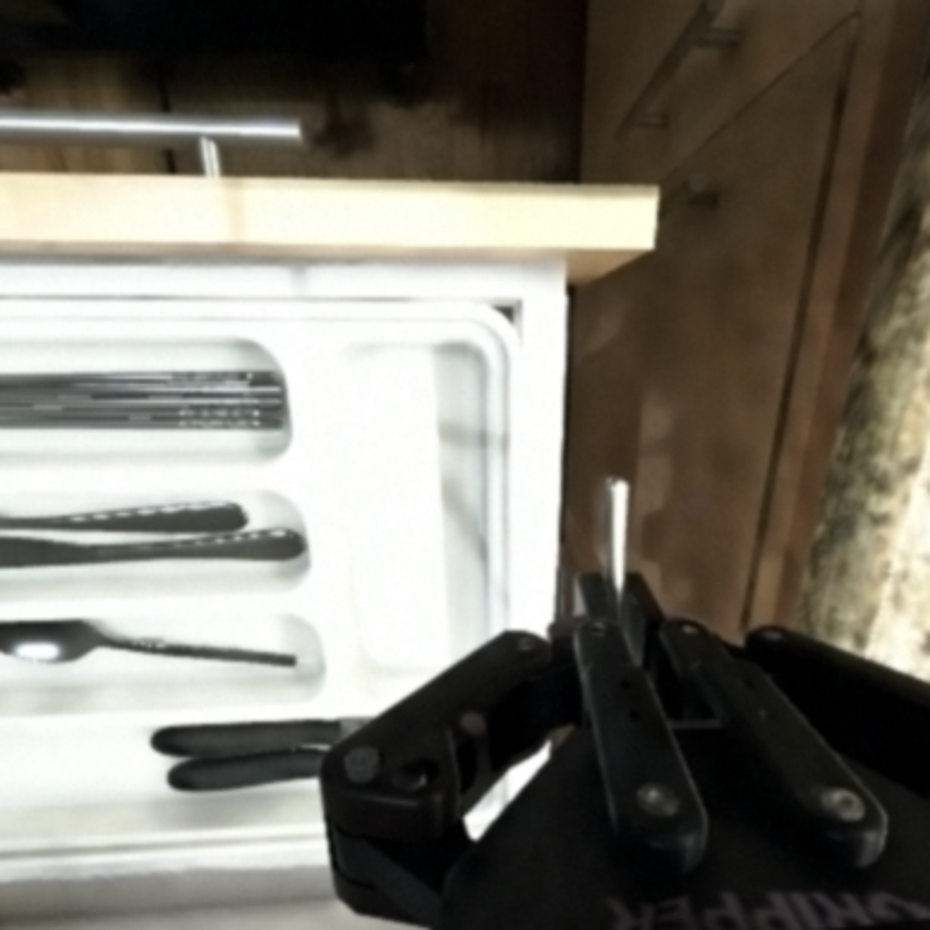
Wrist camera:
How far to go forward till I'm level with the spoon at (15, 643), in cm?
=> 10.2 cm
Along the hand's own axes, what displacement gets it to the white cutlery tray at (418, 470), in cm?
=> 8.1 cm to the left, then 1.9 cm up, then 12.2 cm forward
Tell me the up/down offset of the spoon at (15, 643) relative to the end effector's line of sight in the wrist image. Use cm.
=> 7.4 cm down
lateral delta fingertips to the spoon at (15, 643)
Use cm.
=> 30.9 cm to the left
